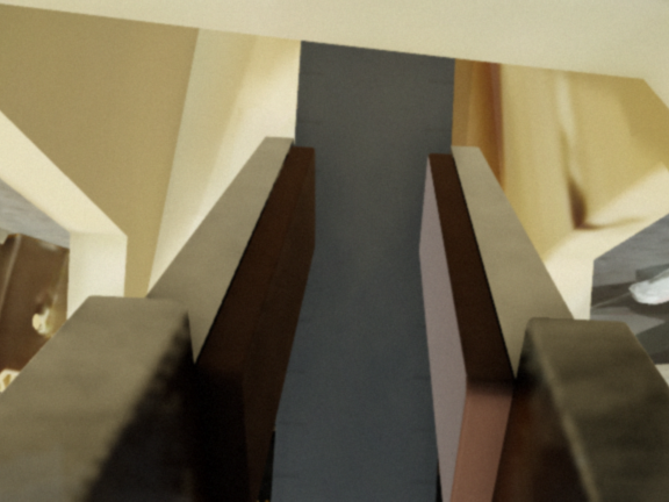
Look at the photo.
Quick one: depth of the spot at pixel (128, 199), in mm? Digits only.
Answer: 107
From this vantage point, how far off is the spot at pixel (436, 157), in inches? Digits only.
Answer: 3.1
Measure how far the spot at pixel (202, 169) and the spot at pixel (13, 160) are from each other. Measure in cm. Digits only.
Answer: 5.3
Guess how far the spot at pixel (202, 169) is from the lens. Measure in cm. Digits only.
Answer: 13.0
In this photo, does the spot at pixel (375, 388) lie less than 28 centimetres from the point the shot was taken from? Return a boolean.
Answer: true
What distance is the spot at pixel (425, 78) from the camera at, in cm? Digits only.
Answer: 12.5
